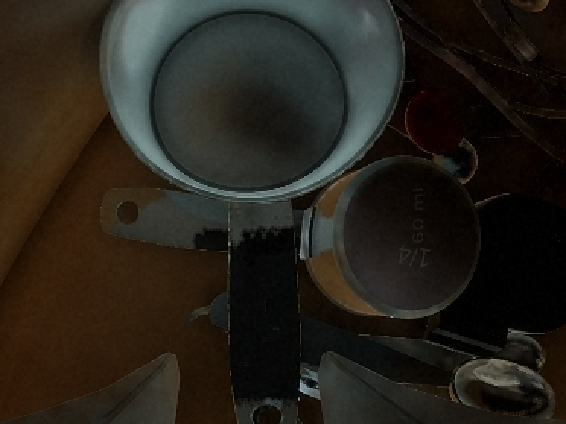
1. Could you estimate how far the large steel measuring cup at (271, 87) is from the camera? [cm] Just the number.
15.3
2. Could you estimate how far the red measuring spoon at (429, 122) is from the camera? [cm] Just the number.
15.5
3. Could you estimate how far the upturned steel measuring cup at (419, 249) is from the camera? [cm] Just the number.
11.6
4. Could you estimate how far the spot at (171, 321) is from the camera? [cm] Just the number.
14.3
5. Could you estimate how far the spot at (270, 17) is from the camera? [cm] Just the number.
15.6
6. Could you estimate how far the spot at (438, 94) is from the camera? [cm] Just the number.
14.9
